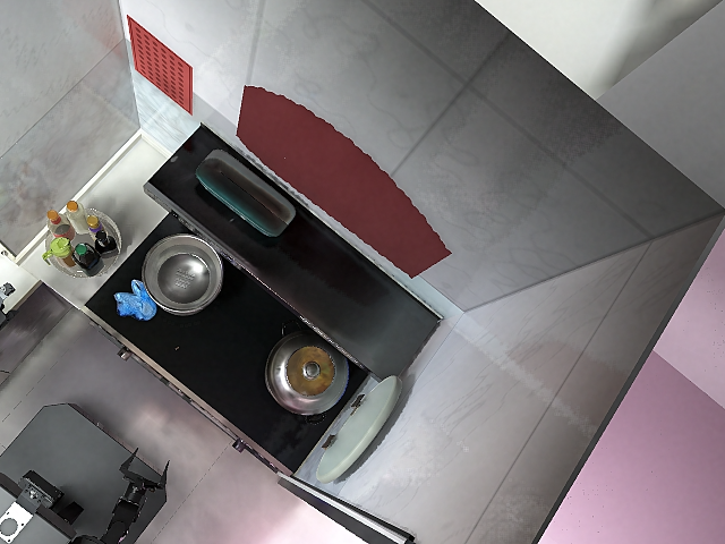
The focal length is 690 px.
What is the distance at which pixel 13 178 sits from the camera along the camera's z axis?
1808mm

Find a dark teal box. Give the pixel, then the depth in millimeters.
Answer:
[232, 180], 1886 millimeters

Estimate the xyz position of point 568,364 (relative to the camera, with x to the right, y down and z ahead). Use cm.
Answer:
(31.4, 14.1, 107.2)

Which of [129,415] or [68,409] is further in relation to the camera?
[129,415]

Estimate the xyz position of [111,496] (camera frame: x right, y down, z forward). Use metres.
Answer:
(-0.970, 0.869, 2.647)

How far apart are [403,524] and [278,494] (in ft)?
6.470

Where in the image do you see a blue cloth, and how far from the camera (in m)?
(135,306), 2.282 m

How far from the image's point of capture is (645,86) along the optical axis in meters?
1.962

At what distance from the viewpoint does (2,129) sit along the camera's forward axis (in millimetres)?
1594

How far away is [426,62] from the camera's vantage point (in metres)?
1.122

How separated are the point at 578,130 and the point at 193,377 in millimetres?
1641

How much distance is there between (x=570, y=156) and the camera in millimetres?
1090

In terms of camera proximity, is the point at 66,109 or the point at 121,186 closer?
the point at 66,109

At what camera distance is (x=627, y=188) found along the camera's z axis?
1.069 meters

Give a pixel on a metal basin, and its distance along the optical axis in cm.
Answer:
(189, 288), 224.8 cm

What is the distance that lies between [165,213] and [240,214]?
0.602 metres

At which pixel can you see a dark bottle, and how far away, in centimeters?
(91, 260), 211.3 centimeters

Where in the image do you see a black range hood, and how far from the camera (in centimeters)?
(313, 269), 196.8 centimeters

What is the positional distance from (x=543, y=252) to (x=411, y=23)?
0.538 metres

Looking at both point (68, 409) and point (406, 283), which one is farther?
point (68, 409)

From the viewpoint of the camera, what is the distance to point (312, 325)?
6.434 feet

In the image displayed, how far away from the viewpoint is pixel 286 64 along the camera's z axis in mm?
1405

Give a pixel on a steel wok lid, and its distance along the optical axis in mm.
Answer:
(310, 388), 2167 mm
